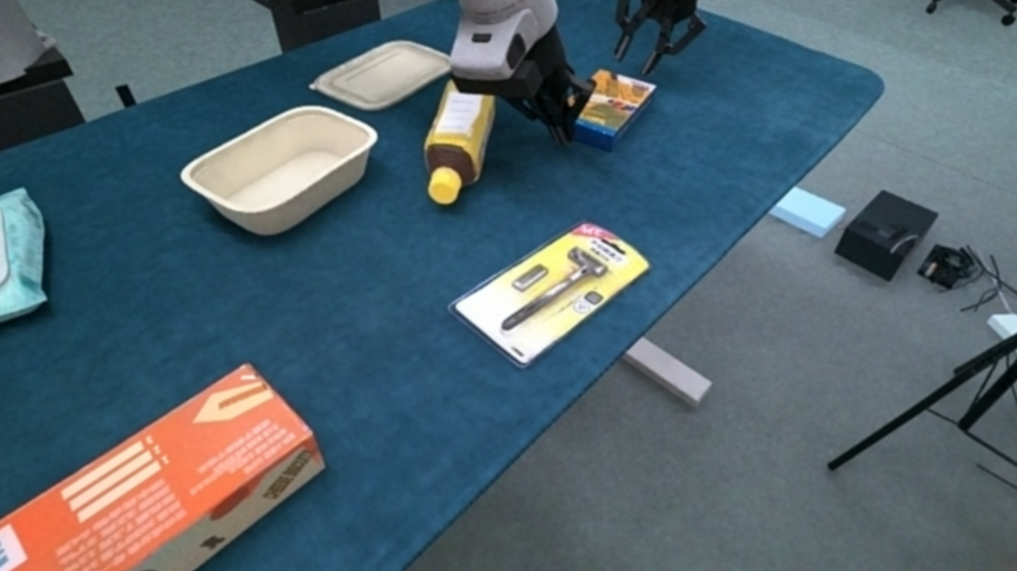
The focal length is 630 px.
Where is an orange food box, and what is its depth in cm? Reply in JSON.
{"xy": [134, 506], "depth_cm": 40.4}
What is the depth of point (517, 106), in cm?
75.0
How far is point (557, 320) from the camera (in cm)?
59.4
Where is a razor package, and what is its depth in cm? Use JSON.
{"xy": [553, 297], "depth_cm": 60.0}
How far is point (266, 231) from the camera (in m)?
0.650
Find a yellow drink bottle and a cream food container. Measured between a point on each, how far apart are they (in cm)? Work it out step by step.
Yellow drink bottle: at (454, 124), depth ≈ 71.9 cm
Cream food container: at (257, 174), depth ≈ 71.6 cm
Difference in the image plane ≈ 23.0 cm
Depth difference = 71.9 - 71.6 = 0.3 cm
Straight-line distance = √(difference in the image plane² + depth difference²) = √(23.0² + 0.3²) = 23.0 cm
